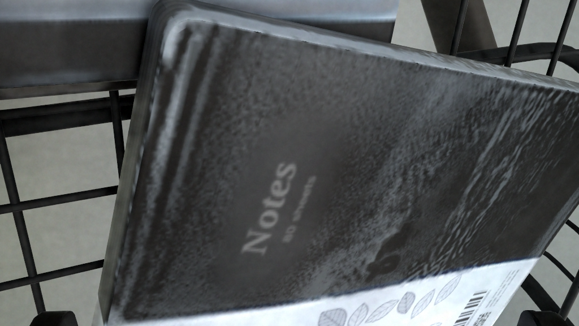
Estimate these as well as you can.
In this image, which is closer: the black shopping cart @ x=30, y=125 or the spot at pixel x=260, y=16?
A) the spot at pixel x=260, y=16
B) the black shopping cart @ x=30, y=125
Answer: A) the spot at pixel x=260, y=16
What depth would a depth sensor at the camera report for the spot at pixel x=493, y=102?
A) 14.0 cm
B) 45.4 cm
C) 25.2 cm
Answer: A) 14.0 cm
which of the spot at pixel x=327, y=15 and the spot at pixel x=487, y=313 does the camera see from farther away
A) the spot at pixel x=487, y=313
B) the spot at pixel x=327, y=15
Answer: A) the spot at pixel x=487, y=313
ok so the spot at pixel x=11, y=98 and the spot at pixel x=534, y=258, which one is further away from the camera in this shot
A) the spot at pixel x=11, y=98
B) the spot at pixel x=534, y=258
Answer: B) the spot at pixel x=534, y=258
